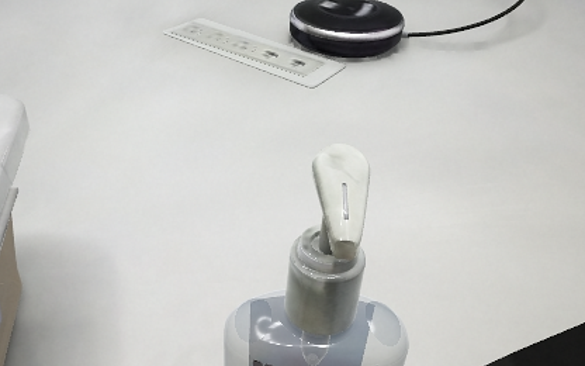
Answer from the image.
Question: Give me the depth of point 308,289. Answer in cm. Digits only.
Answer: 19.0

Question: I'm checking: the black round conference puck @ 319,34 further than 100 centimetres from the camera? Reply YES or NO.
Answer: NO.

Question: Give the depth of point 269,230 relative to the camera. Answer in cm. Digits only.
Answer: 41.3

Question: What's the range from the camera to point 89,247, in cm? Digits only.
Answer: 38.6

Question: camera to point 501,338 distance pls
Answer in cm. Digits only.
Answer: 34.6

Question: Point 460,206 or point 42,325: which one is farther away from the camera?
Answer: point 460,206

